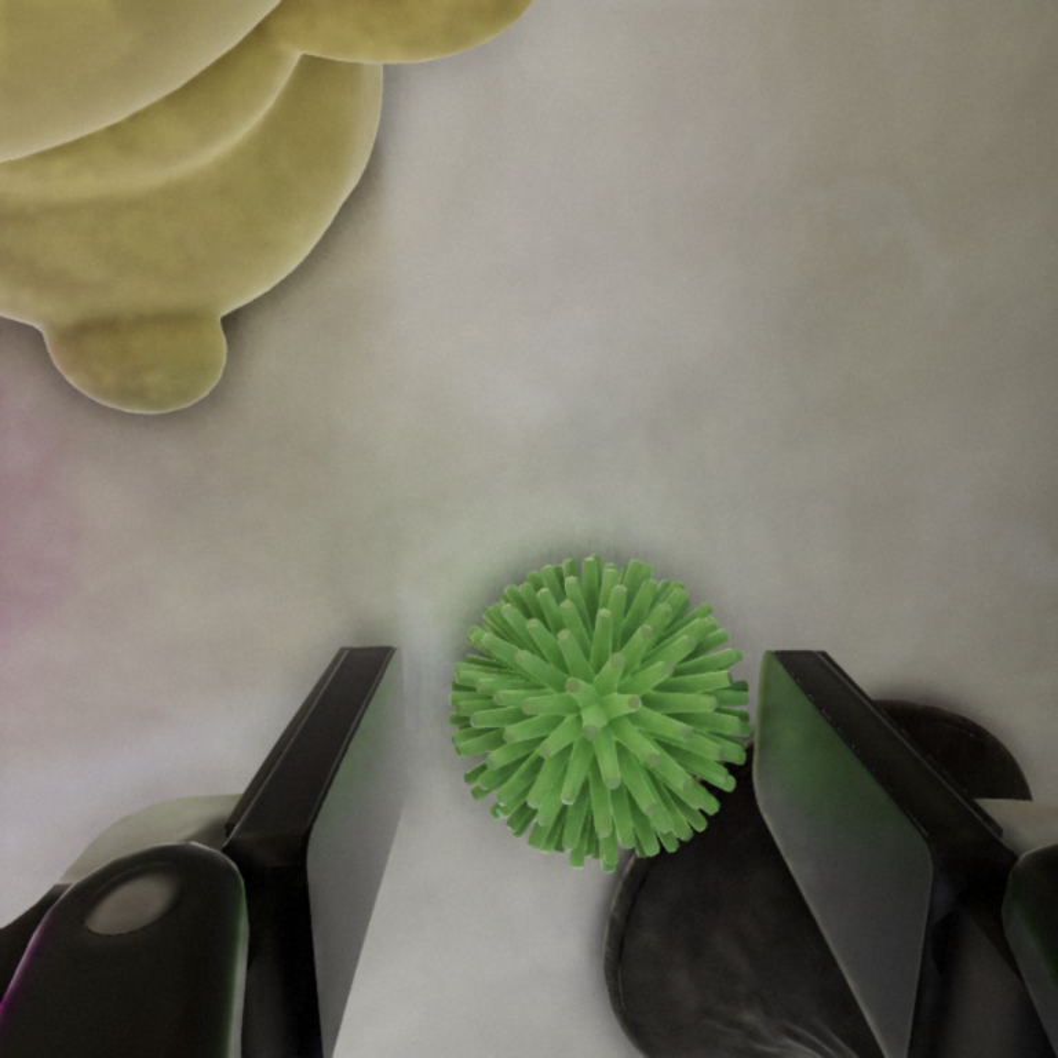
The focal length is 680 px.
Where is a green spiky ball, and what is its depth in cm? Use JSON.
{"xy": [576, 683], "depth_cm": 7.4}
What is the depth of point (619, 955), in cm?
12.7
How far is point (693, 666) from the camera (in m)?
0.085
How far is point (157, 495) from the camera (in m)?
0.091
